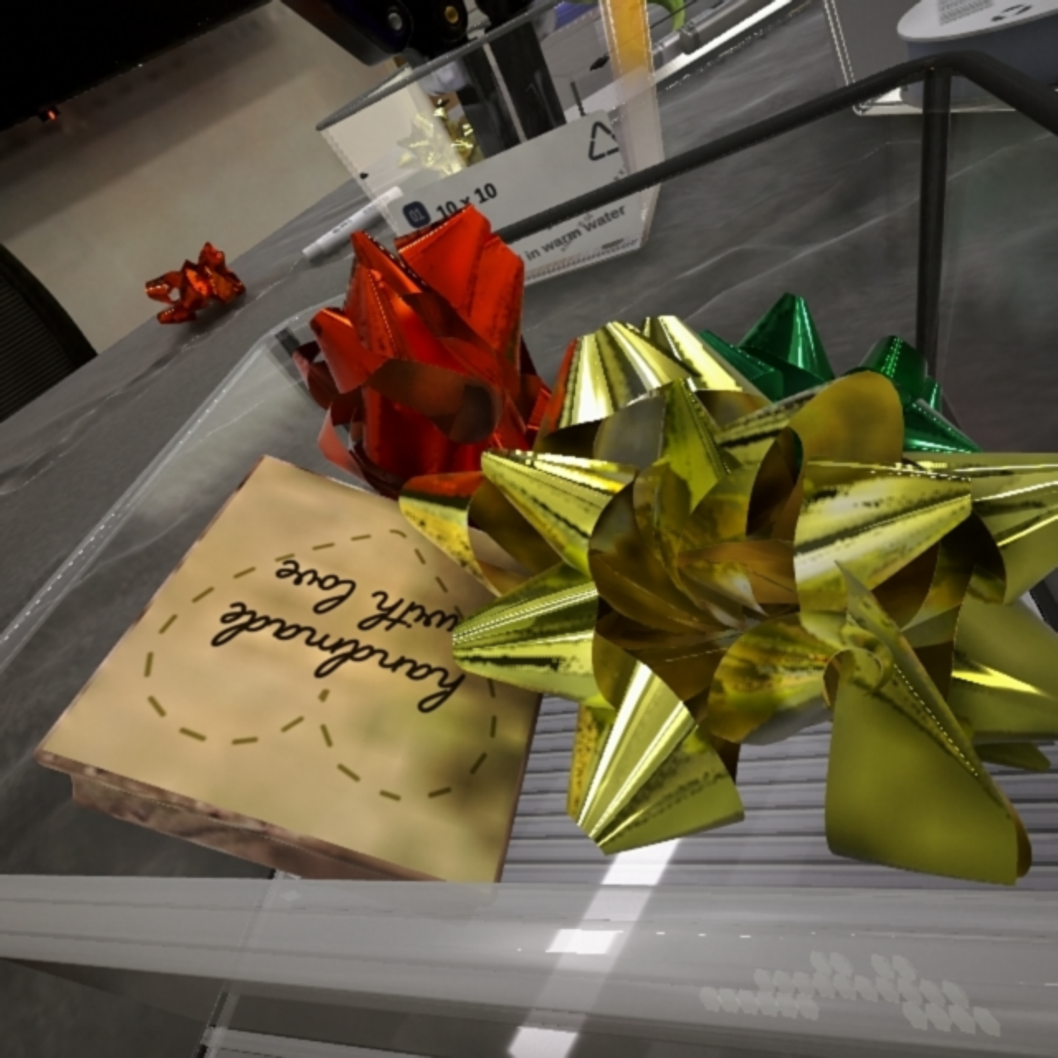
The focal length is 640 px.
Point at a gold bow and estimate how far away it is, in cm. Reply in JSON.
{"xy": [827, 612], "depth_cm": 5.4}
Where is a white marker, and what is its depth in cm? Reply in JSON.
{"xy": [343, 235], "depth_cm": 44.8}
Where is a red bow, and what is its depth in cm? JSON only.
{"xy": [427, 347], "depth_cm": 9.8}
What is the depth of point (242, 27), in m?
1.638
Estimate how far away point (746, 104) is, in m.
0.305
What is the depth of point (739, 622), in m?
0.070
